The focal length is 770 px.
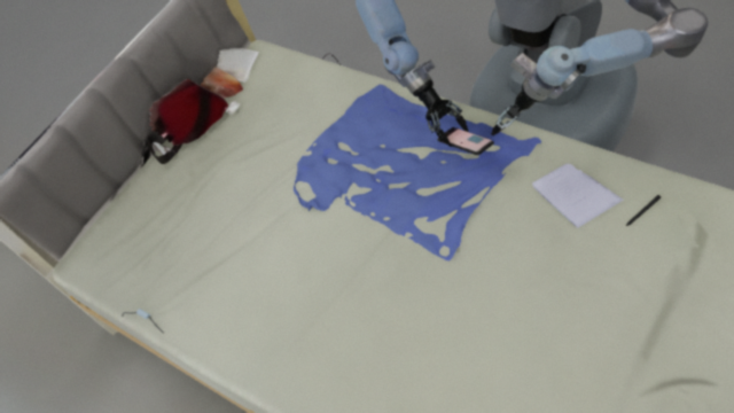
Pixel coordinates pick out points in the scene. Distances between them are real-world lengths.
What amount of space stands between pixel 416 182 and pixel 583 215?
0.509 meters

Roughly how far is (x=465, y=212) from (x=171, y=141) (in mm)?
1076

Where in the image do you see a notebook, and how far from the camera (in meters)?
(578, 205), 2.203 meters

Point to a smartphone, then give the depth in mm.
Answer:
(457, 141), 2280 mm

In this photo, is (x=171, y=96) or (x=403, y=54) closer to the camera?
(x=403, y=54)

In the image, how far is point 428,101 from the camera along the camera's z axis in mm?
2272

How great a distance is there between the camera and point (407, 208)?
2.334 meters

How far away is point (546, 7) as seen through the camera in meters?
2.296

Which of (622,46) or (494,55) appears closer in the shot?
(622,46)

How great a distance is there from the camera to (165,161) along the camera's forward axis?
2.662 m

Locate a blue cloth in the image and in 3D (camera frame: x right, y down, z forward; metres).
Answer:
(401, 121), at (0.115, -0.282, 2.541)

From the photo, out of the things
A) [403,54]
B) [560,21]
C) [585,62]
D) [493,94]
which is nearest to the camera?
[585,62]

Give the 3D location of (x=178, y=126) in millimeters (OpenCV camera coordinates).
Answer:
(-651, -275, 2662)

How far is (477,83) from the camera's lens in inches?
113.76

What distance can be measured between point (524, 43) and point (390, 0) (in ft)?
1.590

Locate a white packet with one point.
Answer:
(235,63)

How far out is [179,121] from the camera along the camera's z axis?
265.9 cm

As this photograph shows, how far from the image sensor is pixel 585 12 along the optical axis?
254.6 centimetres

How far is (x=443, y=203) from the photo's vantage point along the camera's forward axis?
2314mm

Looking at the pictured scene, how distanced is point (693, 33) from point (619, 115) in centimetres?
78.5

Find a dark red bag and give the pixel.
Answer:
[179, 119]

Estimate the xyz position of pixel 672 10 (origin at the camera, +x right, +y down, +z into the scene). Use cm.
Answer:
(79.6, -50.9, 200.7)
